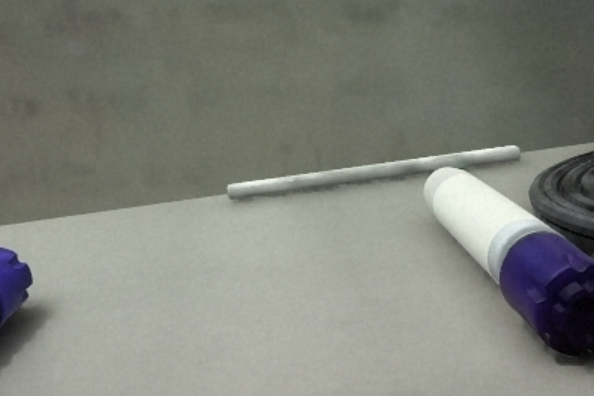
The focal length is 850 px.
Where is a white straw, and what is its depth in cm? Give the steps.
Pixel: (402, 165)
Edges: (228, 192), (520, 152)
Size in the image = sqrt((520 - 228)**2 + (192 - 152)**2) = 295 px
Real size ~ 12.5 cm
Depth = focal length * real size / size in the image = 850 * 12.5 / 295 = 36.0 cm
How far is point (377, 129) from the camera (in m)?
0.944
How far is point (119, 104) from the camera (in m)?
0.901
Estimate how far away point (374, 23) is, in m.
0.922
